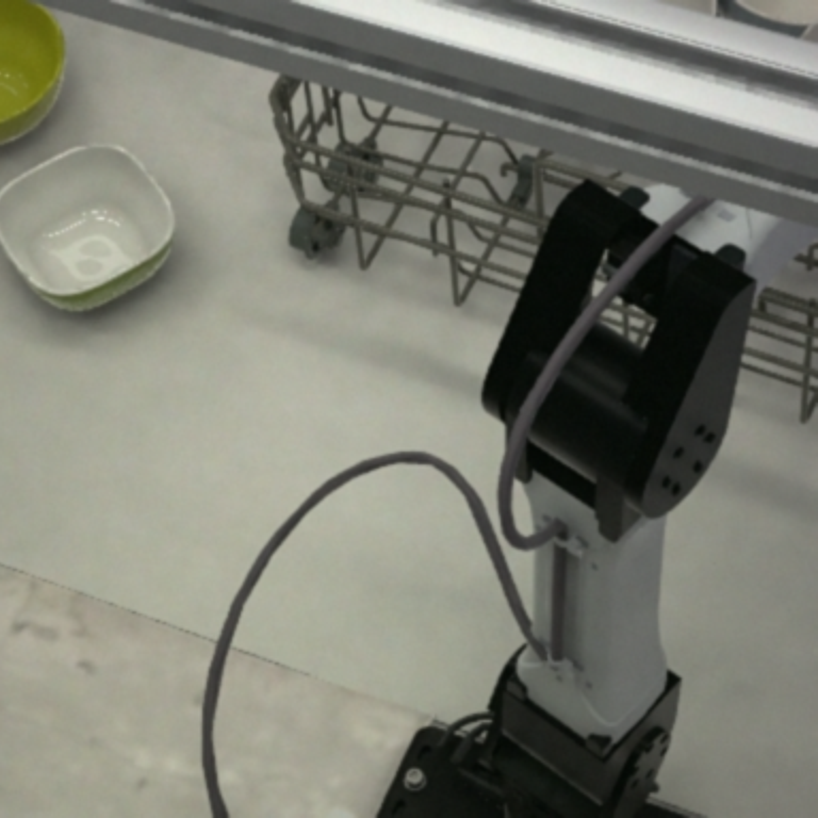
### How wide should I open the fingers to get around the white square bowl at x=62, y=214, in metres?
0.10

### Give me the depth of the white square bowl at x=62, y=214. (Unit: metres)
1.97

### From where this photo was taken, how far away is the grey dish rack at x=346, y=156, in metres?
1.79

